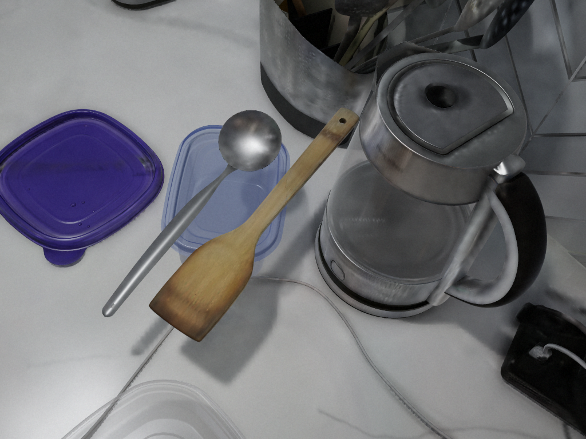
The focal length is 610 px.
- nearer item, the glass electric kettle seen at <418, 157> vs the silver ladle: The glass electric kettle.
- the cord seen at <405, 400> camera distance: 22.9 inches.
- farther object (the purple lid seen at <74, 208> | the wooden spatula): The purple lid.
